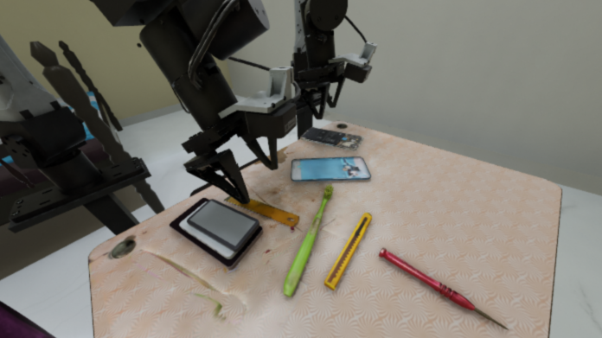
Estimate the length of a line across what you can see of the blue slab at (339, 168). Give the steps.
True span ≈ 15.4 cm
Endpoints: (291, 170), (367, 167)
Span in the image = √((367 - 291)² + (170 - 167)²) = 76 px
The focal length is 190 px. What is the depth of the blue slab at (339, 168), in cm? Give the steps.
Distance from the camera = focal length · true span / span in the image = 190 · 15.4 / 76 = 38.5 cm
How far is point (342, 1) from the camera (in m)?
0.28
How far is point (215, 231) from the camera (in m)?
0.27
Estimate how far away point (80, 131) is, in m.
0.33
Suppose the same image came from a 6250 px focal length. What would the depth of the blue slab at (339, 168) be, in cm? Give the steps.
Distance from the camera = focal length · true span / span in the image = 6250 · 15.4 / 76 = 1266.4 cm
